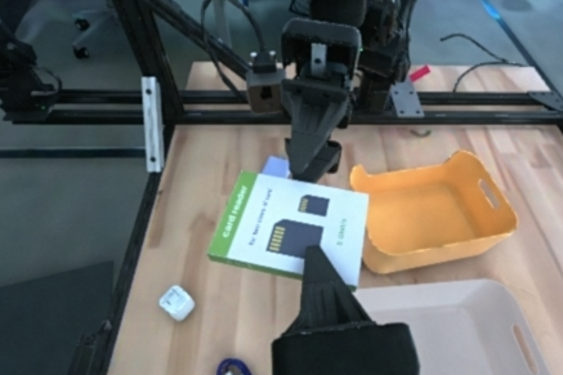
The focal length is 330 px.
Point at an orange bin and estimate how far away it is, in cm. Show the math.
Pixel: (437, 195)
Edges: (425, 166), (444, 261)
Apparent size = sqrt((444 - 425)^2 + (261 - 166)^2) = 97 px
Actual size: about 14.2 cm
Depth = focal length * actual size / apparent size = 330 * 14.2 / 97 = 48.3 cm
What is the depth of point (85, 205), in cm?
144.1
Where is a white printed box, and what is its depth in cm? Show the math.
Pixel: (269, 233)
Edges: (224, 213), (363, 243)
Apparent size = sqrt((363 - 224)^2 + (243 - 213)^2) = 142 px
Actual size: about 11.2 cm
Depth = focal length * actual size / apparent size = 330 * 11.2 / 142 = 26.0 cm
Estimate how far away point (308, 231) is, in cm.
25.8
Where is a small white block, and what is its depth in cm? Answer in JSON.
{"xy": [171, 298], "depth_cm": 38.8}
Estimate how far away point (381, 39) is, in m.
0.387
